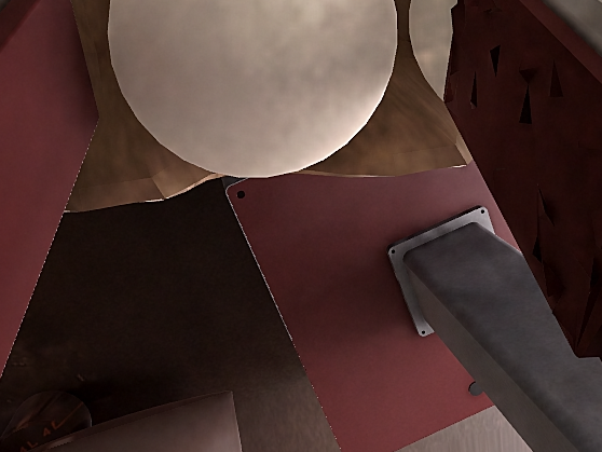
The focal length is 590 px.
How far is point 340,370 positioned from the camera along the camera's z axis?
104.8cm

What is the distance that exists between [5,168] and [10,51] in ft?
0.036

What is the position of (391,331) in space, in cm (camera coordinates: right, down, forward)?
(15.0, 17.4, 104.2)

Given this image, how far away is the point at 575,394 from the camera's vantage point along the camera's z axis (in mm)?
623

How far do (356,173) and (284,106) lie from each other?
0.032 metres

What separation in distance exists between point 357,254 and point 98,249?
0.550m

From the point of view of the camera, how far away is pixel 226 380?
4.464ft

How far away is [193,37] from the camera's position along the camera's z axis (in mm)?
65

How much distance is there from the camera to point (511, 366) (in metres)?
0.690

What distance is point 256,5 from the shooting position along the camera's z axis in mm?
63

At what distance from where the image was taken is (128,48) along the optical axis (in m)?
0.071

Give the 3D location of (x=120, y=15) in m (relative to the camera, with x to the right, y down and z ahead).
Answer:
(-0.023, -0.027, 0.071)

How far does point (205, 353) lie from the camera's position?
1328mm

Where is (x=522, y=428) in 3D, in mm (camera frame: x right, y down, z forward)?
(256, 232, 740)

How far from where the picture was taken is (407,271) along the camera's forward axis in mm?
988

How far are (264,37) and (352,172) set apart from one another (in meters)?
0.038
